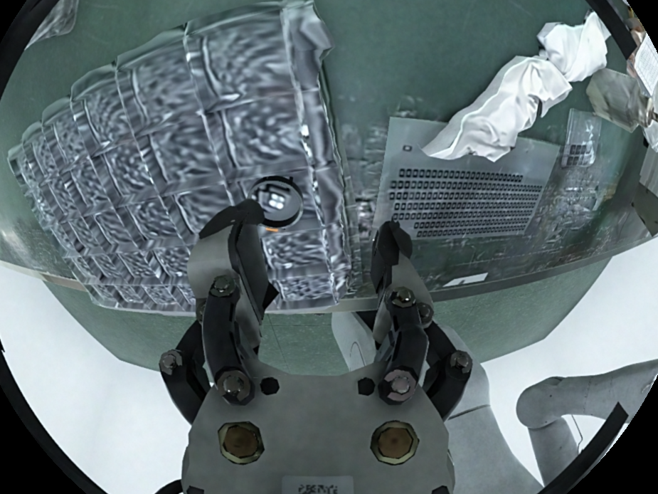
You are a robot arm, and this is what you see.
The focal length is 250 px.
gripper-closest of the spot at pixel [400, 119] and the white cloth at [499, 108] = The spot at pixel [400, 119]
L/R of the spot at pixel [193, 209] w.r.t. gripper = Left
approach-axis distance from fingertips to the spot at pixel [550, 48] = 102 mm
